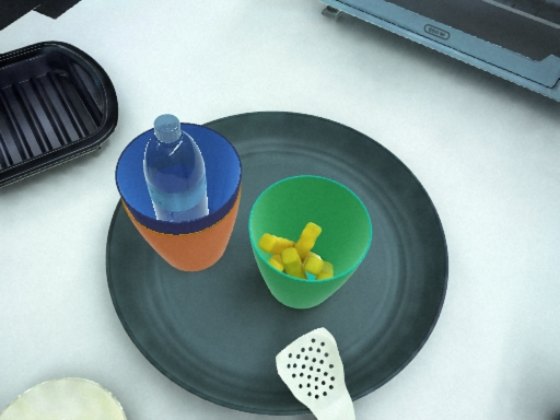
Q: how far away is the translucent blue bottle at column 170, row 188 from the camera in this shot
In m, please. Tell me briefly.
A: 0.276m from the camera.
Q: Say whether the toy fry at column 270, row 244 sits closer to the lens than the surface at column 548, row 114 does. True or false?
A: True.
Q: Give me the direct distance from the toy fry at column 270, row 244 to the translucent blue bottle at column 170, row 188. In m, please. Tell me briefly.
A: Roughly 0.076m.
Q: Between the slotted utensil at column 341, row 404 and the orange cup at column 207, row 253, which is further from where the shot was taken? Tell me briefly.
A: The orange cup is more distant.
